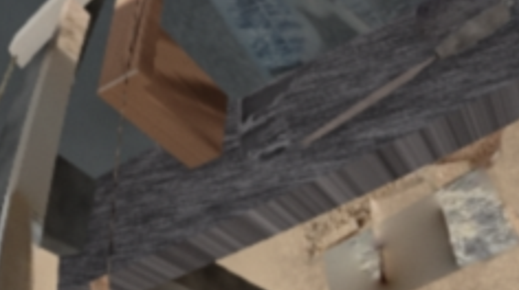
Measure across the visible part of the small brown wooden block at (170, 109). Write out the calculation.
True size ≈ 19.0 cm
Endpoints: (114, 12), (202, 163)
Size in pixels = √((202 − 114)² + (163 − 12)²) = 175 px
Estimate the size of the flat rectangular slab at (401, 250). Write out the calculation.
True size ≈ 50.0 cm
Endpoints: (327, 288), (503, 200)
Size in pixels = √((503 − 327)² + (288 − 200)²) = 197 px
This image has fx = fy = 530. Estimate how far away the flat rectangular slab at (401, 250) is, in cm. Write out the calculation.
Distance = focal length × true size ÷ size in pixels = 530 × 50.0 ÷ 197 = 134.5 cm
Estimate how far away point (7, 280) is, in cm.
37.1
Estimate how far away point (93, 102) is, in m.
1.36
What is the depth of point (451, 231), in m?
1.26
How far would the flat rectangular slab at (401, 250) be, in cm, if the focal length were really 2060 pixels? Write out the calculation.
Distance = focal length × true size ÷ size in pixels = 2060 × 50.0 ÷ 197 = 522.8 cm
